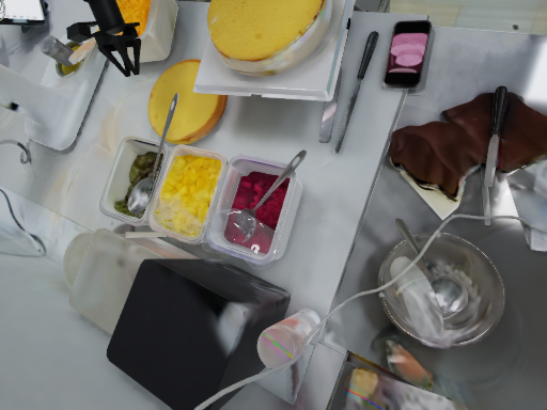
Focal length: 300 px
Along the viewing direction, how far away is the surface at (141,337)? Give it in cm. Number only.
49.2
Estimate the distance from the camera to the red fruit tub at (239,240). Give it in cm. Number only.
60.3
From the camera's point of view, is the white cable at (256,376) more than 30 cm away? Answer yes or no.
yes
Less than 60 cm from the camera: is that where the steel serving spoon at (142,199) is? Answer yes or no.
no
